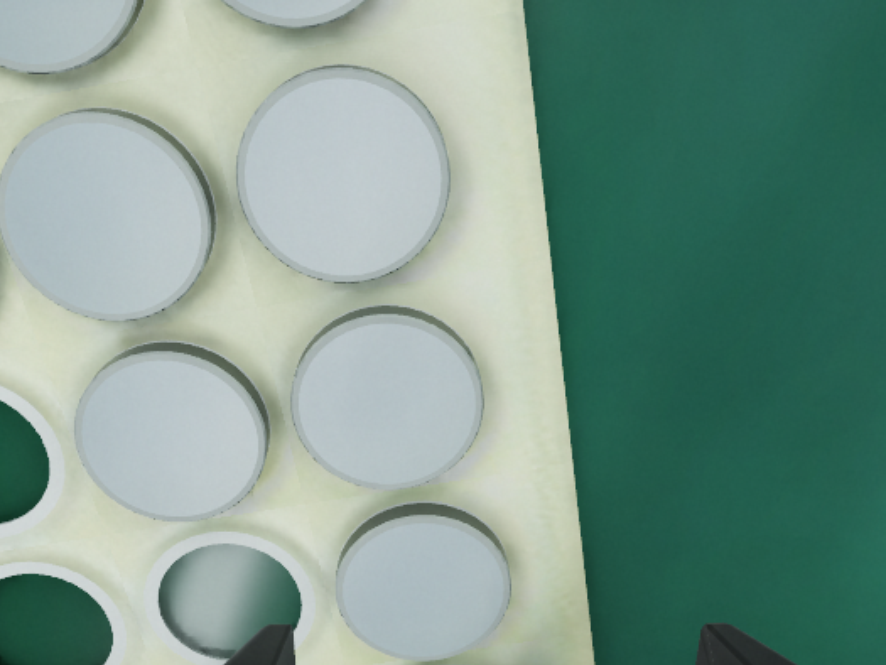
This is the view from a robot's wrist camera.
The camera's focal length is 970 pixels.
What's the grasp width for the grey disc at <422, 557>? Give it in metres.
0.027 metres
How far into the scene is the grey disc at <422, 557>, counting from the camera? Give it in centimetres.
14.5 centimetres
